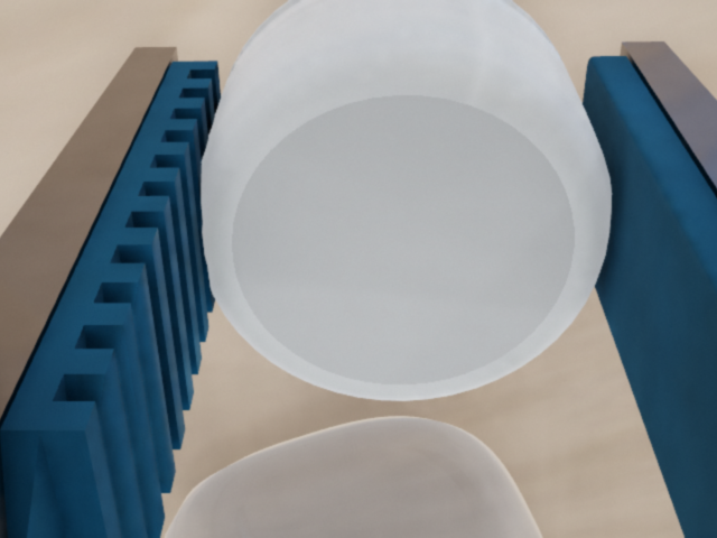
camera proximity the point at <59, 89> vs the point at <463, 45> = point at <463, 45>
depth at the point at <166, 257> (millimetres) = 62
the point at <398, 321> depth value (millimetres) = 78
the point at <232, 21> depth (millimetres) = 127
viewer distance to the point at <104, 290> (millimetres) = 53
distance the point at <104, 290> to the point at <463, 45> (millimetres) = 31
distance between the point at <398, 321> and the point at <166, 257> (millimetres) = 23
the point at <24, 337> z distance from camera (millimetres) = 48
